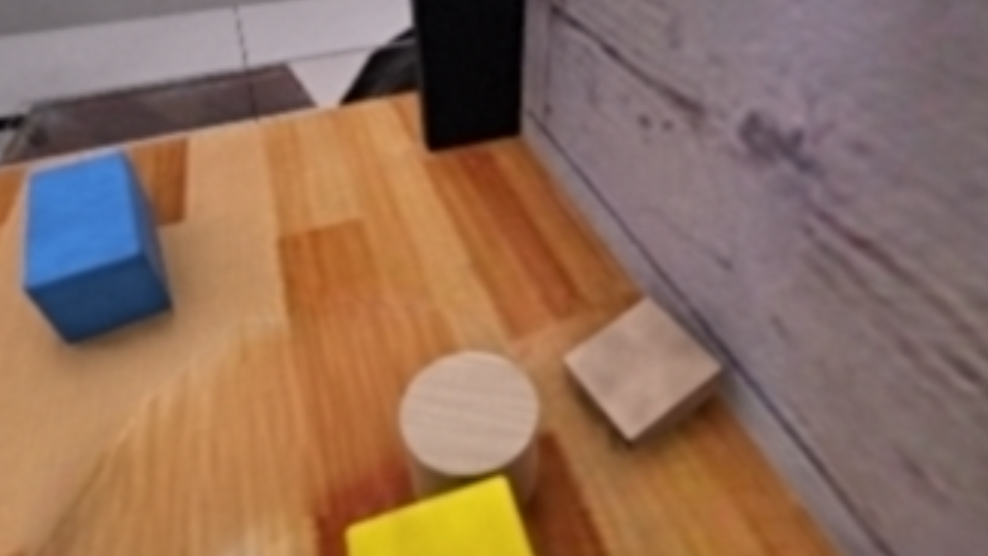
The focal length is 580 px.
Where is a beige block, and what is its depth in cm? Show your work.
Position in the image: (617, 374)
Endpoints: (608, 325), (684, 420)
Size in the image = sqrt((684 - 608)**2 + (420 - 325)**2) = 122 px
True size ~ 3.2 cm
Depth = focal length * true size / size in the image = 580 * 3.2 / 122 = 15.2 cm
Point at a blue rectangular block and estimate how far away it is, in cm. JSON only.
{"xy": [94, 259], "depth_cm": 16.4}
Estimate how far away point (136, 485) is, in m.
0.142
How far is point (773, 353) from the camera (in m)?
0.136
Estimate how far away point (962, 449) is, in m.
0.096
